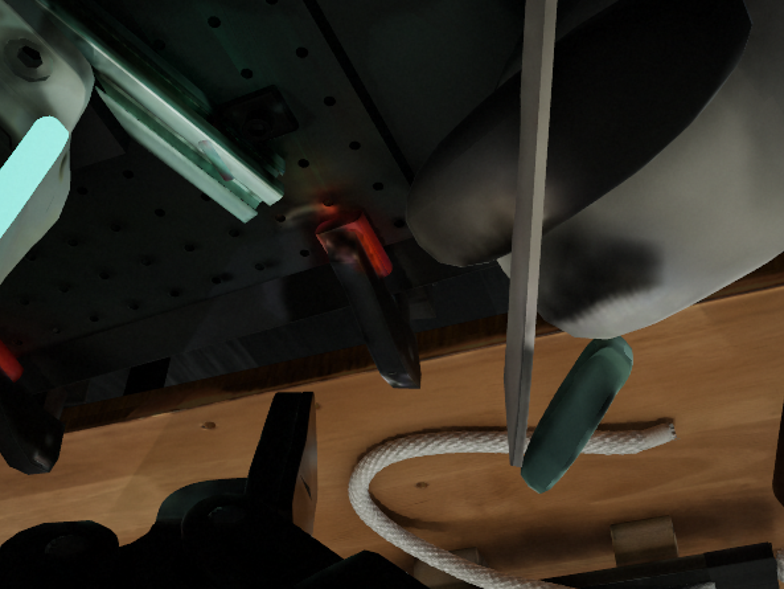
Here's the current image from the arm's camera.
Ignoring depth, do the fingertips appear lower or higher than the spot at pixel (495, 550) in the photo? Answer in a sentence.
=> In the photo, the fingertips appear higher than the spot at pixel (495, 550).
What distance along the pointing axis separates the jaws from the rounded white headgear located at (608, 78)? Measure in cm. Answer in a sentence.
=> The approach depth from the fingertips to the rounded white headgear located at (608, 78) is about 5.4 cm.
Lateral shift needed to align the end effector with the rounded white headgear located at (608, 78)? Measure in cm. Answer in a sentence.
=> The horizontal offset in the image from the tool tip to the rounded white headgear located at (608, 78) is 2.4 cm to the right.
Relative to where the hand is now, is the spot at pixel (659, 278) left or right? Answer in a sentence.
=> To center on the spot at pixel (659, 278), the arm must translate right.
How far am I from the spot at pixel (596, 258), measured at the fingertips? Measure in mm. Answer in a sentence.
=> The spot at pixel (596, 258) is located 87 mm from the end effector's fingertips.
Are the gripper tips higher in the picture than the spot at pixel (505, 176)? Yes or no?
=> No.
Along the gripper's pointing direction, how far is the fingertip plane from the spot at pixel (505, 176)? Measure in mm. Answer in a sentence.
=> Along the gripper's pointing direction, the spot at pixel (505, 176) lies ahead of the fingertips by 69 mm.
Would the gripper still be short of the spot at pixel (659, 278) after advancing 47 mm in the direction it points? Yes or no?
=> Yes.
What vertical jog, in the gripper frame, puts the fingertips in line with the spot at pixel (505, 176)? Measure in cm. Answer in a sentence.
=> In the gripper's frame, the vertical correction needed to align with the spot at pixel (505, 176) is 3.3 cm up.
